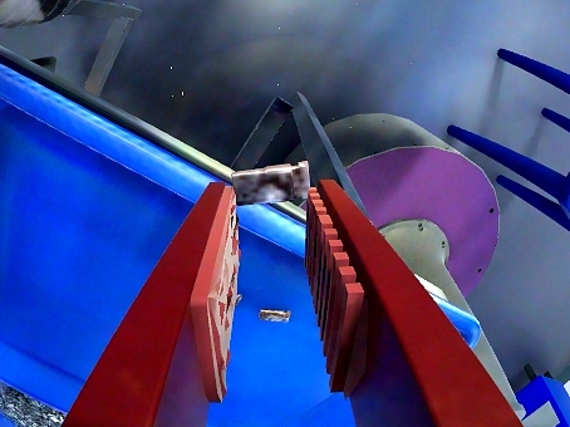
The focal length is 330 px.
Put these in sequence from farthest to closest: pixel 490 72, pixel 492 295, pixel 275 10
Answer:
1. pixel 492 295
2. pixel 490 72
3. pixel 275 10

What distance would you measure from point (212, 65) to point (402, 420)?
845 mm

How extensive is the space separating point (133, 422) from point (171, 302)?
0.016 metres

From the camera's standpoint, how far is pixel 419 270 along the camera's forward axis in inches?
22.34

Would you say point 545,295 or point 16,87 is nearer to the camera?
point 16,87

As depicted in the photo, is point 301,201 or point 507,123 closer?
point 301,201

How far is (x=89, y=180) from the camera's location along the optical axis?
13.5 centimetres

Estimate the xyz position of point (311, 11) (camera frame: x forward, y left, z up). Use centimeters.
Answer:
(70.8, -7.6, 48.8)

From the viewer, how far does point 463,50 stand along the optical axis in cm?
77.6

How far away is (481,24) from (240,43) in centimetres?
69.1

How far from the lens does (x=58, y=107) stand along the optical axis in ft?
0.297

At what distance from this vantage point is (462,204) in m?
0.643

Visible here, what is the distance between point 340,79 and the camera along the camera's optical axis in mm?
802

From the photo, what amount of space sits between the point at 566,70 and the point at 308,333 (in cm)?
129.4

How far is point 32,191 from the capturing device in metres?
0.134

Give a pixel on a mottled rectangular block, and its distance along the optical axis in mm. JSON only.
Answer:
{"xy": [275, 186], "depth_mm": 73}

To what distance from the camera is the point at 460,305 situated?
1.617 ft

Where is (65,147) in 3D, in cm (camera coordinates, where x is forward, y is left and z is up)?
(12.6, 9.9, 2.9)
